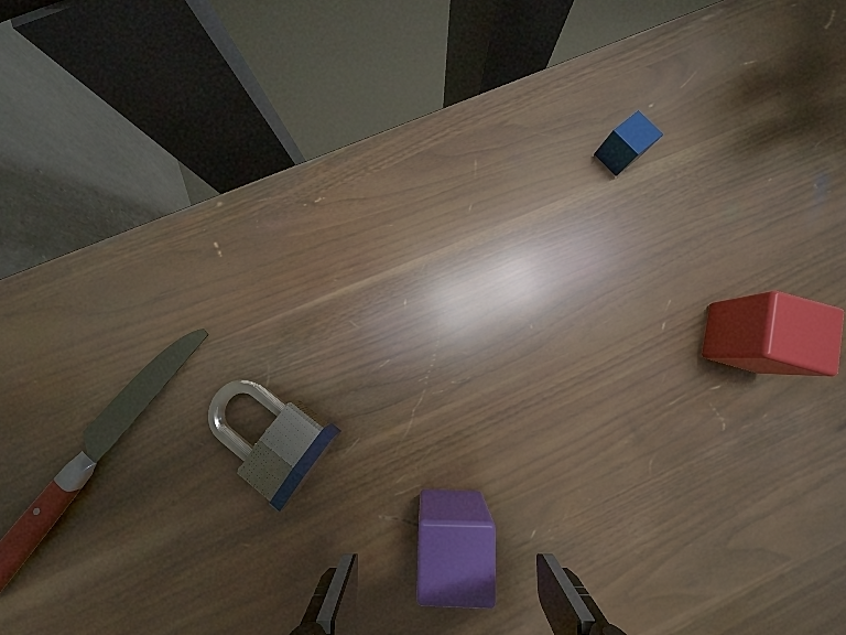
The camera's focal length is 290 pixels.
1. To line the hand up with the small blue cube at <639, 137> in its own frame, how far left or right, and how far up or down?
right: 0.139 m / up: 0.253 m
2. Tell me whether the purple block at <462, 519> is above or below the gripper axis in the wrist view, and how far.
up: 0.014 m
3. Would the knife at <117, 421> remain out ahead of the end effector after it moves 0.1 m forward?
no
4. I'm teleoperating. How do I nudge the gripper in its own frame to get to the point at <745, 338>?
right: 0.186 m / up: 0.112 m / forward: 0.024 m
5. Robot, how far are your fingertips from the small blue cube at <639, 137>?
0.291 m
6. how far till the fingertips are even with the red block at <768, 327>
0.013 m
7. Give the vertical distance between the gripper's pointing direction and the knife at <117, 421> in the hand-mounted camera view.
up: 0.056 m
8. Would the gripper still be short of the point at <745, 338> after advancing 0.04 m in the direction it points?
no
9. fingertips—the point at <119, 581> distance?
0.221 m
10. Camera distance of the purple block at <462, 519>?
0.160 m
